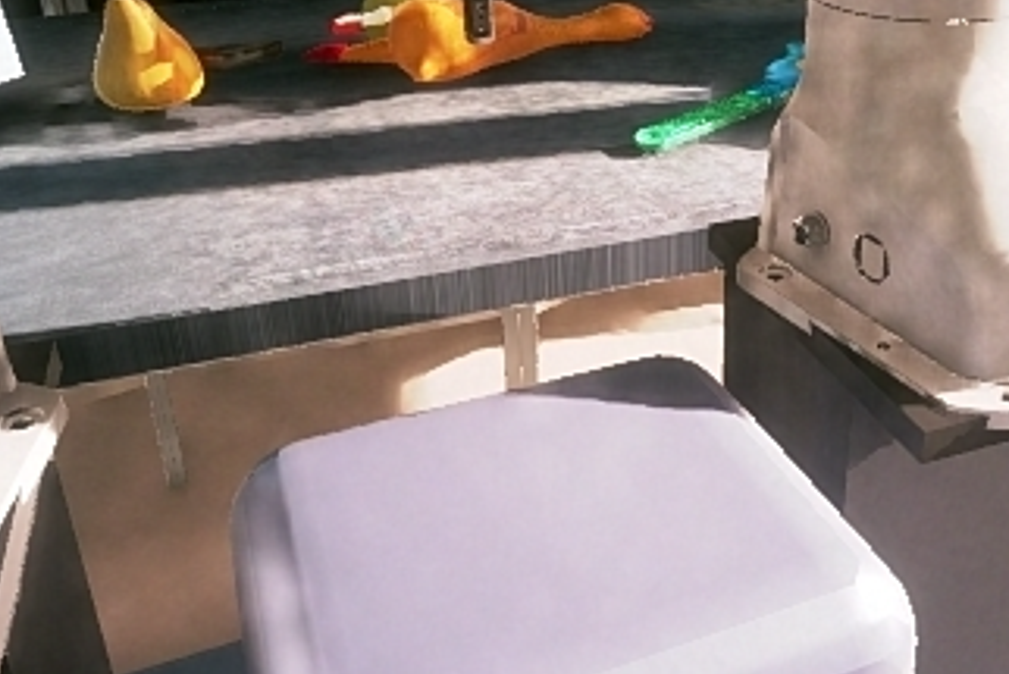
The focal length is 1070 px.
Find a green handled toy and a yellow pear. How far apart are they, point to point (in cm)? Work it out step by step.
Green handled toy: at (775, 73), depth ~ 82.6 cm
Yellow pear: at (136, 70), depth ~ 79.2 cm
Offset across the image ~ 47.7 cm
Depth offset = 82.6 - 79.2 = 3.4 cm
Distance = sqrt(offset across the image**2 + depth offset**2) = sqrt(47.7**2 + 3.4**2) = 47.8 cm
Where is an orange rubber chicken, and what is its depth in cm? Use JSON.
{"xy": [433, 45], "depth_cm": 84.2}
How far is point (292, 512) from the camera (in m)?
0.373
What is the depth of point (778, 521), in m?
0.363
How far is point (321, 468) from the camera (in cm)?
39.4
